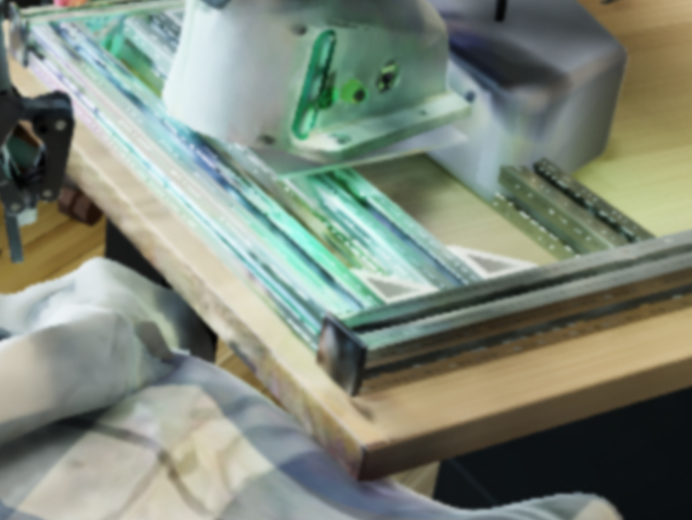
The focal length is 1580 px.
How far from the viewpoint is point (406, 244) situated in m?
1.025

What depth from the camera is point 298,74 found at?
3.414 ft

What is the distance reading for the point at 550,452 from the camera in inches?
71.29

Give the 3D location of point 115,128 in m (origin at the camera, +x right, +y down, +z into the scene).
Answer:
(-0.170, -0.097, 1.162)

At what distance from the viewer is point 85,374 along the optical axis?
2.938 ft

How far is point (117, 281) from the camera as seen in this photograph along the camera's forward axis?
1.039 metres

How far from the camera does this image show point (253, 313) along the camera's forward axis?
996 millimetres

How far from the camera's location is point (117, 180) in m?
1.119

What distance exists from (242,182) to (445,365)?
0.655ft

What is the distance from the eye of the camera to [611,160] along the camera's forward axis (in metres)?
1.242

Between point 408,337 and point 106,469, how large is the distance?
19.3cm

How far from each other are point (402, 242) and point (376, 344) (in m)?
0.124

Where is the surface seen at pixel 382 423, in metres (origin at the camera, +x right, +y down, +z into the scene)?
(0.021, 0.095, 0.916)

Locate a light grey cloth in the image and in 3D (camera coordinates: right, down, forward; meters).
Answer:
(80, 333), at (-0.153, 0.042, 0.904)
